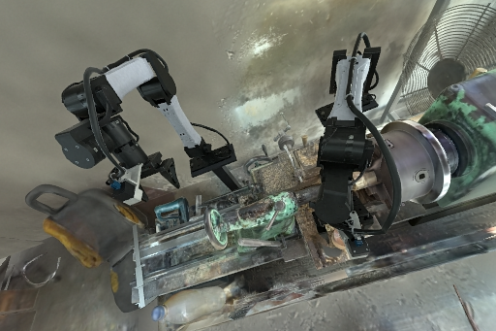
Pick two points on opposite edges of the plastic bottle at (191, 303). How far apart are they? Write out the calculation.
Real size: about 9.4 cm
Edges: (186, 290), (197, 318)
Apparent size = sqrt((197 - 186)^2 + (318 - 290)^2) = 30 px
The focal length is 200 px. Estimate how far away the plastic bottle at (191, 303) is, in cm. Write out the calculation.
Distance = focal length * real size / apparent size = 200 * 9.4 / 30 = 62.7 cm
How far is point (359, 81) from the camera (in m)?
0.389
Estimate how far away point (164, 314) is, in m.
0.499
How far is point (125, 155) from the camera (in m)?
0.438
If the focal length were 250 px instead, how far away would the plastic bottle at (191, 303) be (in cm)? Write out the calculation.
Distance = focal length * real size / apparent size = 250 * 9.4 / 30 = 78.3 cm
